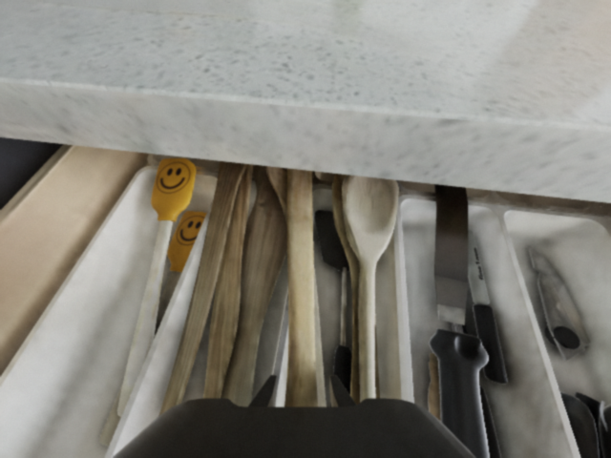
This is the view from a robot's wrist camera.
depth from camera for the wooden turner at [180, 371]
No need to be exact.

14 centimeters

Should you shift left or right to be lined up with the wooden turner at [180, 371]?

left

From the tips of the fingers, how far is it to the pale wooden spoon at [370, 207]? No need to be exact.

14 centimeters

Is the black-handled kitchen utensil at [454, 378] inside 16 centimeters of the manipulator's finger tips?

yes

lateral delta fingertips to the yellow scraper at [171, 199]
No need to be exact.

14 centimeters left

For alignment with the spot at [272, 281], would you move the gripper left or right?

left

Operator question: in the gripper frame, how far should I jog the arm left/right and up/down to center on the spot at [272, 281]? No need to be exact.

3 centimeters left, 5 centimeters up

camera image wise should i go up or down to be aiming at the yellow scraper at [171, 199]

up

